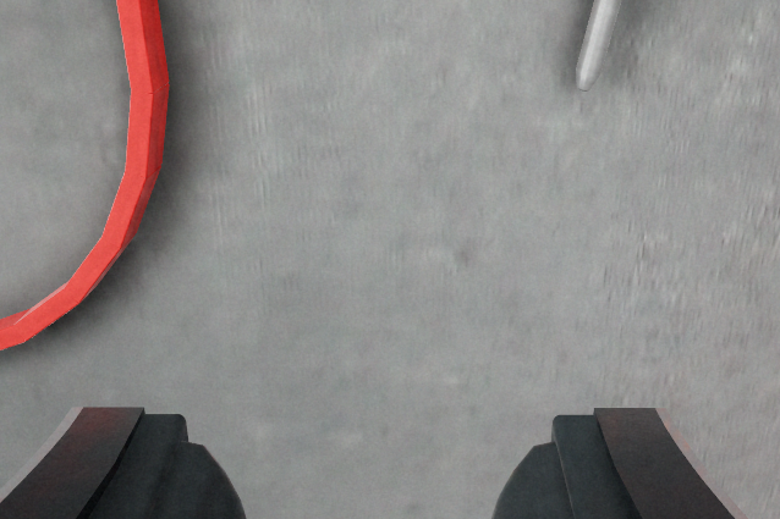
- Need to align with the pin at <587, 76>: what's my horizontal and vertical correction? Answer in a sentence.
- The in-plane displacement between the gripper axis and the pin at <587, 76> amounts to 3.2 cm to the right and 2.8 cm up.
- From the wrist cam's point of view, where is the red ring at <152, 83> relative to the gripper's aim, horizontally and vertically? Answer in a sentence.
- The horizontal and vertical correction to target the red ring at <152, 83> is 3.9 cm to the left and 2.5 cm up.
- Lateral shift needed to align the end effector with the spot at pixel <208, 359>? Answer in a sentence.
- The TCP must translate sideways to align with the spot at pixel <208, 359>, by 3.7 cm to the left.
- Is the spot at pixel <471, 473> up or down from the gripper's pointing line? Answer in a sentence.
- For pointing at the spot at pixel <471, 473>, the required vertical shift in the end effector's frame is down.
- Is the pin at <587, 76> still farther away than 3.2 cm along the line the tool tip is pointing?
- yes
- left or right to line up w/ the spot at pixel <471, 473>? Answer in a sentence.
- Relative to the end effector, the spot at pixel <471, 473> falls on the right.
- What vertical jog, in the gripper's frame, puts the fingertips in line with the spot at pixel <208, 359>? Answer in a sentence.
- For the arm to point straight at the spot at pixel <208, 359>, its up/down shift in the tool frame is 3.2 cm down.
